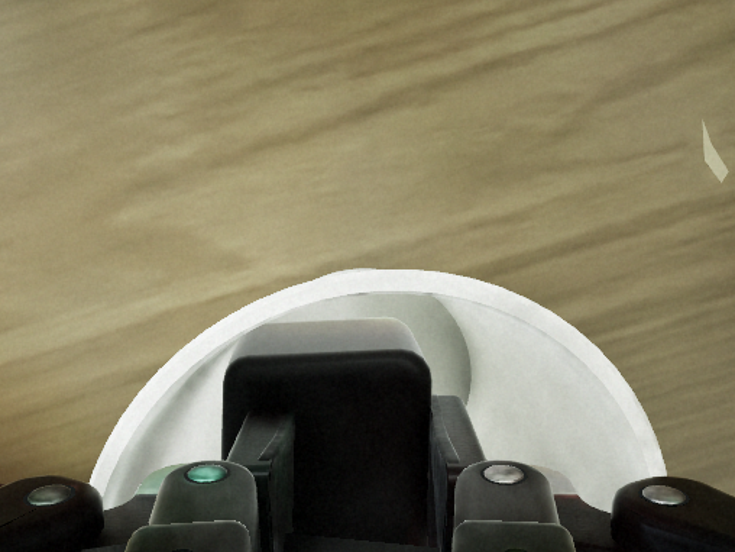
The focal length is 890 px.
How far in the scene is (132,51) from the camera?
228mm

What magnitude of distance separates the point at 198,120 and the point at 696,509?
16.6cm

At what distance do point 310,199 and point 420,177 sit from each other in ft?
0.097

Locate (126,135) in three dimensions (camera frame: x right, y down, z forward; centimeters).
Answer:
(-6.3, -3.7, 23.1)

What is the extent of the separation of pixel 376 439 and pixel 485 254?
9.9 centimetres

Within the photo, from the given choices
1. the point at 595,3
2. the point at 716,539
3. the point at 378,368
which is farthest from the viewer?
the point at 595,3

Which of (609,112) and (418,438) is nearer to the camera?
(418,438)

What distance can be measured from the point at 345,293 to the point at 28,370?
14.9cm

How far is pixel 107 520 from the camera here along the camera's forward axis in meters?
0.111

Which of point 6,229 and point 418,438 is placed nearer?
point 418,438

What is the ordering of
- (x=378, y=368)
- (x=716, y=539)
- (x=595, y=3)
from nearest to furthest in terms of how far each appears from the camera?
(x=716, y=539)
(x=378, y=368)
(x=595, y=3)

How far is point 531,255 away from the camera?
0.235 meters

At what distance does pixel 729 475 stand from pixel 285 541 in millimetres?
157

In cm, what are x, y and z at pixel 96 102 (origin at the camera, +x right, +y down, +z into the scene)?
(-7.0, -4.5, 23.0)

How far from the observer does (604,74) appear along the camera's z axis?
22.8 cm

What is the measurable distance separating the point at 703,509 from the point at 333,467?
6.4cm

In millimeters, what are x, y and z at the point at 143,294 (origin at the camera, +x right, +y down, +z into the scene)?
(-60, 5, 238)

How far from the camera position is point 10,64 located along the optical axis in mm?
228

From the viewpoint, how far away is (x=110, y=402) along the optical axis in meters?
0.242

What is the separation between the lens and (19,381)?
0.792ft

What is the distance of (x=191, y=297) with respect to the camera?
238 mm

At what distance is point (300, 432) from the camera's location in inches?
5.81
